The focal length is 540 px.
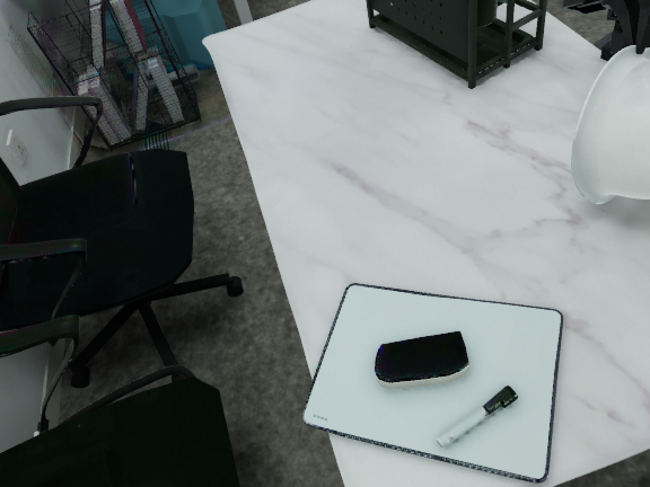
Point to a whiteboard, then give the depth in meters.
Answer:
(413, 428), 0.655 meters

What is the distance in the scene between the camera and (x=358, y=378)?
70.9 centimetres

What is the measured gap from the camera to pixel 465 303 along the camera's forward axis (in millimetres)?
749

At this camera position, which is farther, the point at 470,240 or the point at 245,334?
the point at 245,334

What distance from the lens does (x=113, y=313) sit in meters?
1.781

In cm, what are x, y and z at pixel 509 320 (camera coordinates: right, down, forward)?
(24.4, 10.2, 72.0)

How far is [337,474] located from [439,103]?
90.5 centimetres

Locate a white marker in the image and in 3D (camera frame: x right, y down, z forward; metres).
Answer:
[451,435], at (0.147, 0.223, 0.629)

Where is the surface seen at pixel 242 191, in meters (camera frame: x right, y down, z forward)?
(-0.315, -0.199, 2.040)

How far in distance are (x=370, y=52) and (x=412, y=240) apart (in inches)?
21.49

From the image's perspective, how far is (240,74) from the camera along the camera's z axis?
48.69 inches

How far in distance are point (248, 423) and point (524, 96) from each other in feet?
3.447

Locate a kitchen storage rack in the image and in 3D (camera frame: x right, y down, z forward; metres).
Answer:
(436, 24), at (0.214, -0.423, 1.044)

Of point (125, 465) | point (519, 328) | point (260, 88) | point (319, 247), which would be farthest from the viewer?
point (260, 88)

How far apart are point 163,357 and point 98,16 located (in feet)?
4.322

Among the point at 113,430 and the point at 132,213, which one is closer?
the point at 113,430

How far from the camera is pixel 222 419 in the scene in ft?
3.272

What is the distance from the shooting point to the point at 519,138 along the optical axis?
0.938 m

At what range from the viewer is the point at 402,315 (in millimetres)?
756

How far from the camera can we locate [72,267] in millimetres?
1307
